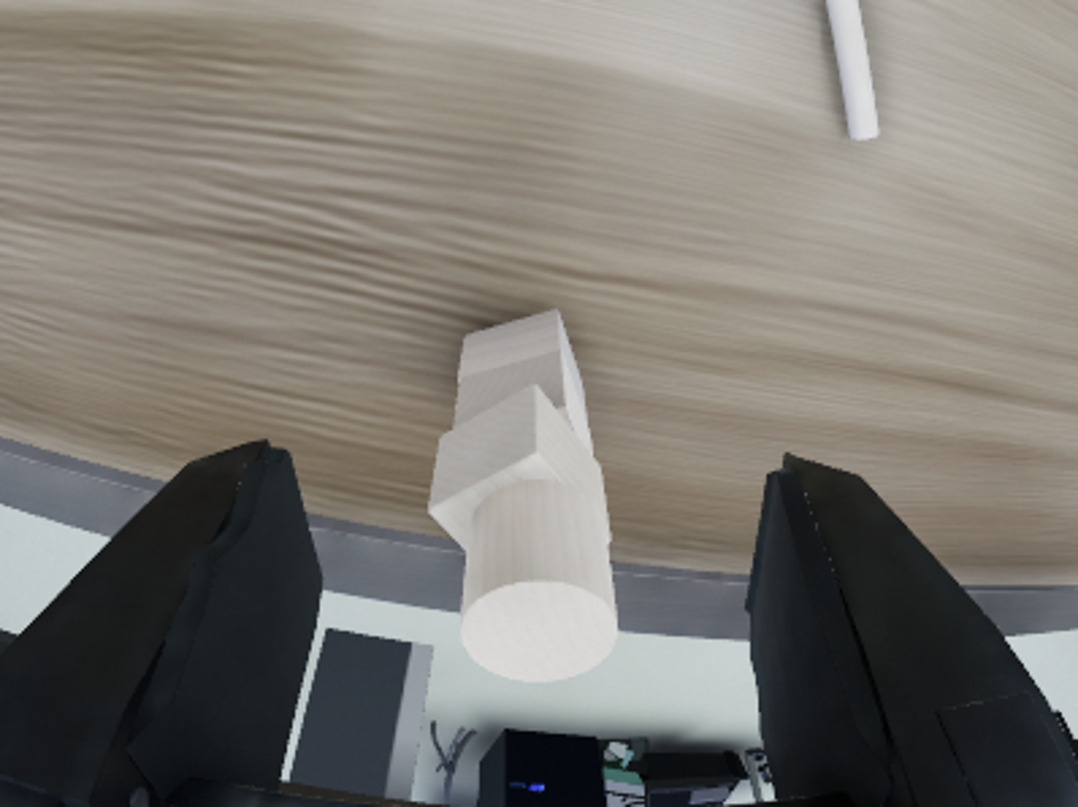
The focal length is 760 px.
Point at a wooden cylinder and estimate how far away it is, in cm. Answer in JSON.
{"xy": [553, 559], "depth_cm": 13.0}
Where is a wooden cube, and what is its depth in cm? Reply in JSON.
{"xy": [472, 475], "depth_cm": 15.6}
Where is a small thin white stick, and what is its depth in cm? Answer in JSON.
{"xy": [857, 88], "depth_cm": 19.7}
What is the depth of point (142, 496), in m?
0.253
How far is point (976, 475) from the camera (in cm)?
27.2
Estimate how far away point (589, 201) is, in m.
0.219
